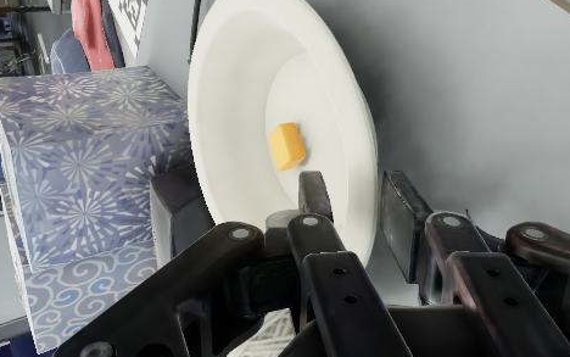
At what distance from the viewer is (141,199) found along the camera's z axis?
1.224 ft

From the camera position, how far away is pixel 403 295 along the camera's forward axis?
0.229 metres

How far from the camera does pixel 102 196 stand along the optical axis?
351mm

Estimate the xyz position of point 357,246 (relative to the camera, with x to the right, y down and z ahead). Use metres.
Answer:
(0.026, 0.025, 0.184)

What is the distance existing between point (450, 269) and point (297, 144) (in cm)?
15.5

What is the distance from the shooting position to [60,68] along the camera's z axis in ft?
1.954

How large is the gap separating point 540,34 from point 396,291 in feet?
0.419

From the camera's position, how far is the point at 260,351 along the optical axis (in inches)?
9.64

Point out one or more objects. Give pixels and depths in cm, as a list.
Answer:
- small orange block (288, 141): 25.5 cm
- patterned tissue box (76, 124): 32.6 cm

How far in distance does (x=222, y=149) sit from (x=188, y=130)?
82 millimetres

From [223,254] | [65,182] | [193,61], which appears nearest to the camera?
[223,254]

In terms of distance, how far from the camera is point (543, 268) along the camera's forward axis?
12.3cm

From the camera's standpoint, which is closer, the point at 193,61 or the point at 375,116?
the point at 375,116

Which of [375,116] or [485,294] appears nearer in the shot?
[485,294]

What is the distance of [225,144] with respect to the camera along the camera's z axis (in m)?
0.290

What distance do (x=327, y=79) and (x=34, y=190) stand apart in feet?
0.769

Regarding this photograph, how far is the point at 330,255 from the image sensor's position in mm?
105

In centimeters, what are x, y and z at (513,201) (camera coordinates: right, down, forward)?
(7.8, 0.7, 17.4)
